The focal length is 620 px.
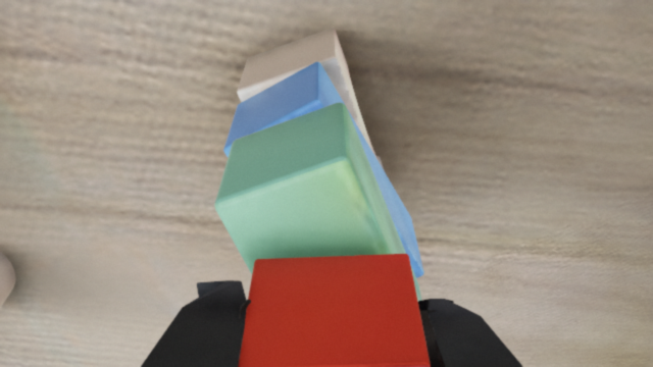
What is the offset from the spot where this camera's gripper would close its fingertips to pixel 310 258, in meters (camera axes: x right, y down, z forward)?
(-0.004, -0.014, 0.001)

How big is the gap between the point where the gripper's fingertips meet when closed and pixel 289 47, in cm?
10.2

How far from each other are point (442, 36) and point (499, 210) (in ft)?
0.229

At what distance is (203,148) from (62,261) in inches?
2.95

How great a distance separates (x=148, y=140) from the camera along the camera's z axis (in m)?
0.211

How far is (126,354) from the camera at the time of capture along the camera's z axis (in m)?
0.260

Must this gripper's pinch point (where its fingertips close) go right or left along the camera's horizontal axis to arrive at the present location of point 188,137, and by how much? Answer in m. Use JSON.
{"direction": "left", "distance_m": 0.048}

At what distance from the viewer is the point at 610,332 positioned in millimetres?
256

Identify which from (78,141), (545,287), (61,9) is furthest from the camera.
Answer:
(545,287)

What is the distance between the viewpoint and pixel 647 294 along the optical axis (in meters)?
0.246

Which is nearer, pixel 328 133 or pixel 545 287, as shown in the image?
pixel 328 133

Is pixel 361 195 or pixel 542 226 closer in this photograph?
pixel 361 195

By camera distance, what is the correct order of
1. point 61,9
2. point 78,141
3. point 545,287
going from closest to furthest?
1. point 61,9
2. point 78,141
3. point 545,287

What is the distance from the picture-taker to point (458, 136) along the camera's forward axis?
0.694 ft

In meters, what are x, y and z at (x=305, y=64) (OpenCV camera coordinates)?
(-0.006, -0.033, 0.170)

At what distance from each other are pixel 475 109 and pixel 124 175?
123 mm

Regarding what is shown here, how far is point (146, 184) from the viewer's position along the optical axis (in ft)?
0.721

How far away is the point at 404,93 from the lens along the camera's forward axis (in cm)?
20.4

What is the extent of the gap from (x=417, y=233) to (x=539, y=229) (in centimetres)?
4.5

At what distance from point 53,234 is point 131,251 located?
29 mm

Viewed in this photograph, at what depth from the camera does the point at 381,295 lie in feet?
0.357

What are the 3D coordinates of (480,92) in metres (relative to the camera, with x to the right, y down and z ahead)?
(0.050, -0.030, 0.204)

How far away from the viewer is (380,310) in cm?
10.5

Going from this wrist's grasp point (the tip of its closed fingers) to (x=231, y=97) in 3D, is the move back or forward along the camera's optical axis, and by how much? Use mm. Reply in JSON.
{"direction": "forward", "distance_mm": 86}

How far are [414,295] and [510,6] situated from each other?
11.8 centimetres

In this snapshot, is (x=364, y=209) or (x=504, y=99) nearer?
(x=364, y=209)

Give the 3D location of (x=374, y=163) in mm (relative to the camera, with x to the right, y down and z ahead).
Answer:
(14, -6, 174)
